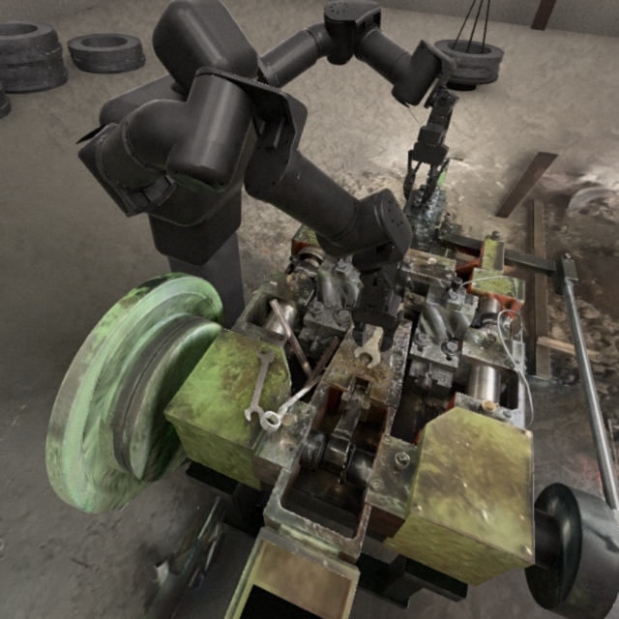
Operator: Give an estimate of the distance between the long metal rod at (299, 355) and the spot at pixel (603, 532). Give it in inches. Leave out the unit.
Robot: 24.2
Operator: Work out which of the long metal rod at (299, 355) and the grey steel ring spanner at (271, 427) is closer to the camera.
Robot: grey steel ring spanner
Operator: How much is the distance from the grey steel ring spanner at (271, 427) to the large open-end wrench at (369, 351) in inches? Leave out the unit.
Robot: 11.7
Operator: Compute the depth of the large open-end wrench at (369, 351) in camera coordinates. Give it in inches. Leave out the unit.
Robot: 34.6
